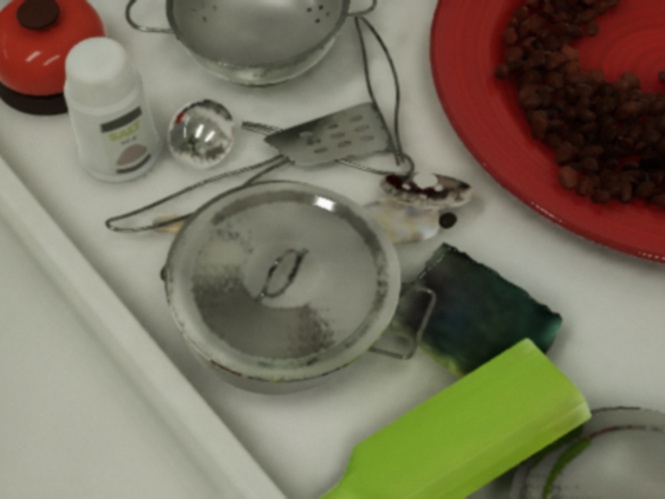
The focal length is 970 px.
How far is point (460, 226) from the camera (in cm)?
47.4
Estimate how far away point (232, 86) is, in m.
0.534
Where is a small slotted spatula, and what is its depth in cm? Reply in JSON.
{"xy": [306, 154], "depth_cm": 49.4}
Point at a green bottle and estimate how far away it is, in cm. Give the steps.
Location: (498, 440)
Edges: (422, 403), (476, 489)
Apparent span = sqrt((476 - 422)**2 + (489 - 403)**2) = 102 px
True span ~ 4.1 cm
Distance = focal length * true span / apparent span = 970 * 4.1 / 102 = 39.0 cm
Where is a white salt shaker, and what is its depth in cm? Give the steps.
Location: (103, 78)
Edges: (72, 121), (146, 98)
Apparent span = sqrt((146 - 72)**2 + (121 - 98)**2) = 77 px
True span ~ 3.8 cm
Distance = focal length * true span / apparent span = 970 * 3.8 / 77 = 47.9 cm
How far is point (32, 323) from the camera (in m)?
0.455
